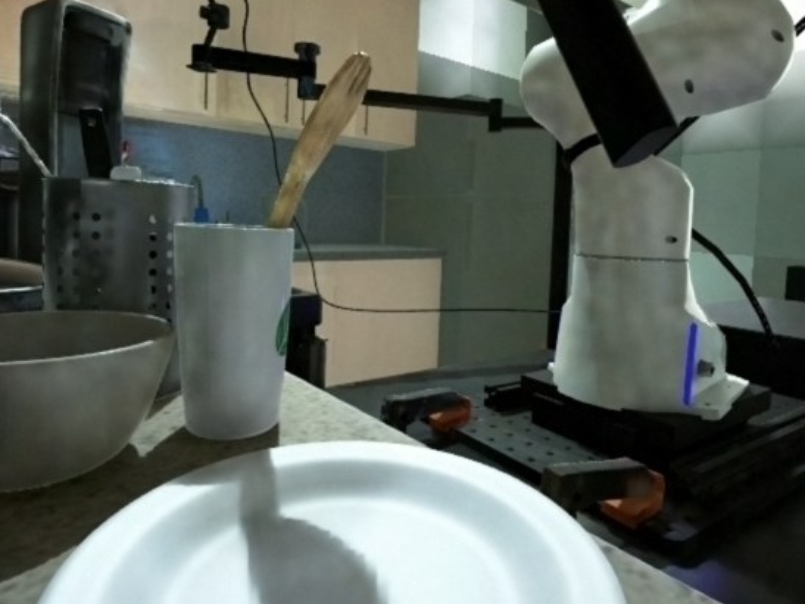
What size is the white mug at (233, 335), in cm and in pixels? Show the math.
Physical span ≈ 14.9 cm
Edge pixels: (233, 225), (233, 438)
Span in the image = 438 - 225 = 213 px
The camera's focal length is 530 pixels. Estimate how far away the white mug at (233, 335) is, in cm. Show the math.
Distance from the camera = focal length * physical span / span in the image = 530 * 14.9 / 213 = 37.1 cm
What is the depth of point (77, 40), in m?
0.785
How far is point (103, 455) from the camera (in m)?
0.314
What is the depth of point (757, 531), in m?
0.401
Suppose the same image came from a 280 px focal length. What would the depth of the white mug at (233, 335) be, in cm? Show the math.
Distance from the camera = focal length * physical span / span in the image = 280 * 14.9 / 213 = 19.6 cm
